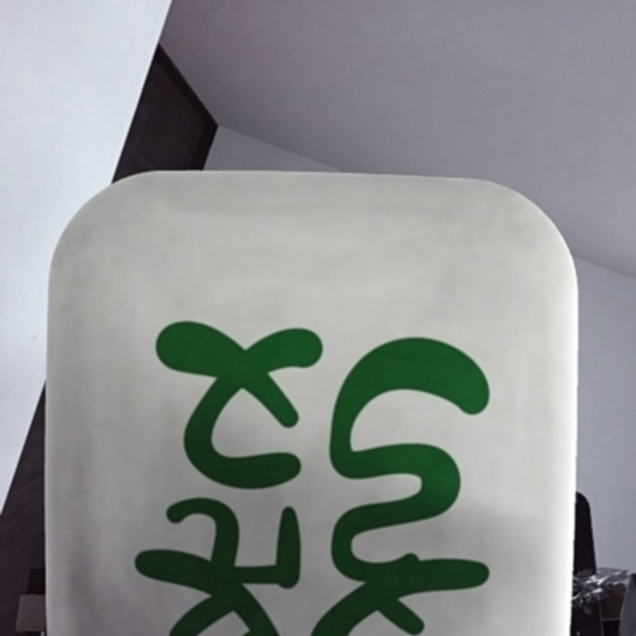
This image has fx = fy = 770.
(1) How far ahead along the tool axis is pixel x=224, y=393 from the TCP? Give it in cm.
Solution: 1.8 cm
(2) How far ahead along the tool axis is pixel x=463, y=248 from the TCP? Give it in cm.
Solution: 3.2 cm
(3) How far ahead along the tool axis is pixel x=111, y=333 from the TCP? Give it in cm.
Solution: 2.4 cm
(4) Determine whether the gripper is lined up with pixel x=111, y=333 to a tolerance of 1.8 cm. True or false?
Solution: false
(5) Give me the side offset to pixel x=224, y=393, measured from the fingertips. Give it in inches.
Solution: left by 0.5 in
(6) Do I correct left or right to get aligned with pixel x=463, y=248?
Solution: right
